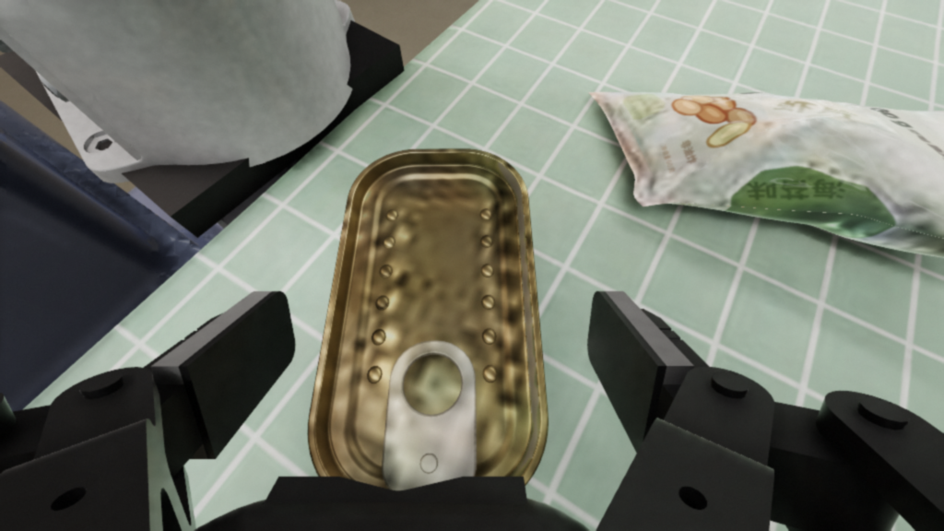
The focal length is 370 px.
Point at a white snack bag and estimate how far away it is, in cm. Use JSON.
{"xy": [898, 177], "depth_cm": 15.8}
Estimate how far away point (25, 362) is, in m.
0.285
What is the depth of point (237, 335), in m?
0.082
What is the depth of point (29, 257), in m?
0.256
